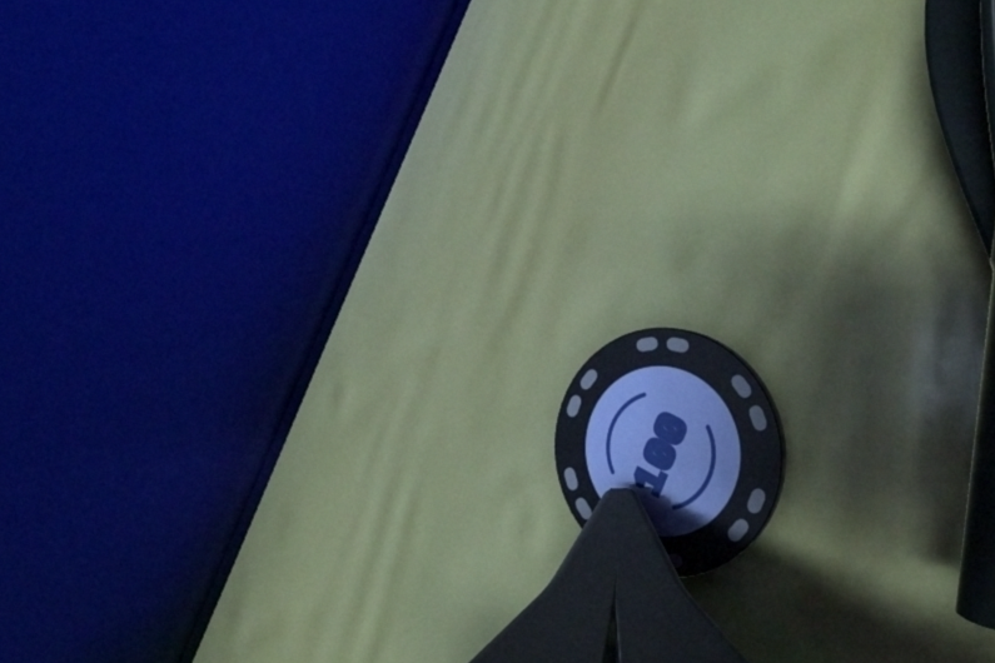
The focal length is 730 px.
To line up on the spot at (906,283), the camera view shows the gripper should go up.
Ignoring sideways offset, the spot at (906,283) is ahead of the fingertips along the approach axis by 0.9 centimetres.
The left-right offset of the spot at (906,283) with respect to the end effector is 4.1 centimetres right.
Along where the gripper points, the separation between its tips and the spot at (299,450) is 3.7 centimetres.
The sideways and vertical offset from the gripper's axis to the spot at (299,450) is 7.1 centimetres left and 1.7 centimetres down.
